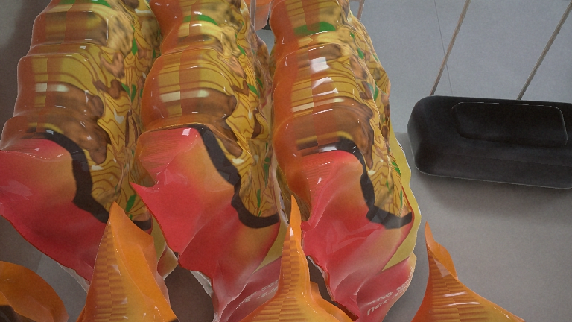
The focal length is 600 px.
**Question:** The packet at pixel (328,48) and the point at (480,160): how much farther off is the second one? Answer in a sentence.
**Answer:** Behind the packet at pixel (328,48), at a greater camera distance, sits the point at (480,160), by 9.6 cm.

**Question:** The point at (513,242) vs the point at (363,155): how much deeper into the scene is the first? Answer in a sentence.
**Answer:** The point at (513,242) is farther from the camera than the point at (363,155) by 11.4 cm.

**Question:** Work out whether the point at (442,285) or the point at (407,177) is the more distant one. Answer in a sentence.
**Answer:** When the point at (442,285) and the point at (407,177) are compared by camera distance, the farther is the point at (407,177).

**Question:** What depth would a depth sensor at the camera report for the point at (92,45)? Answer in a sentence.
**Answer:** The range from the camera to the point at (92,45) is 21.9 cm.

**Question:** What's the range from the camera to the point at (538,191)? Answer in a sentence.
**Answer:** Relative to the camera, the point at (538,191) sits at a depth of 34.5 cm.

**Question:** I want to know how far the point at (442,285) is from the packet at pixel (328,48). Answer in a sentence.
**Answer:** Taking depth into account, the point at (442,285) and the packet at pixel (328,48) are 10.1 cm apart.

